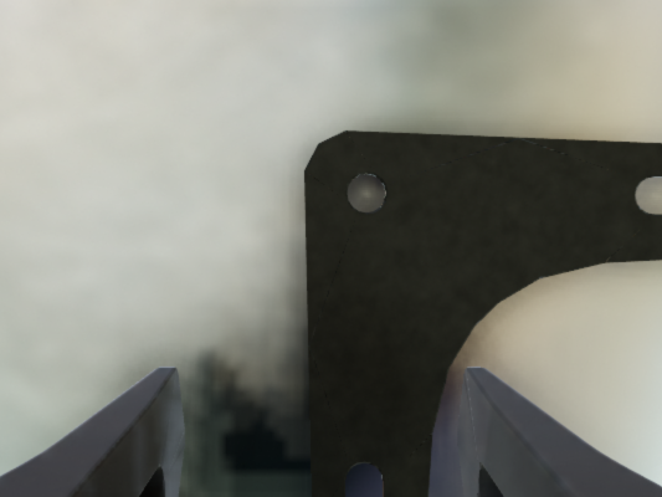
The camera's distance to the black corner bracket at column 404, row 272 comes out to 124 mm.
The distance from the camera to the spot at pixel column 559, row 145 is 125 mm.
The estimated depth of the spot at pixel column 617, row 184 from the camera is 124 mm.
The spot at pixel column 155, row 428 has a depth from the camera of 94 mm.
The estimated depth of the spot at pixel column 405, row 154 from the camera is 124 mm.
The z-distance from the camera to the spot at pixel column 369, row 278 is 124 mm.
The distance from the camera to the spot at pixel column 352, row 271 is 124 mm.
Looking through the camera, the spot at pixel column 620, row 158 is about 125 mm away.
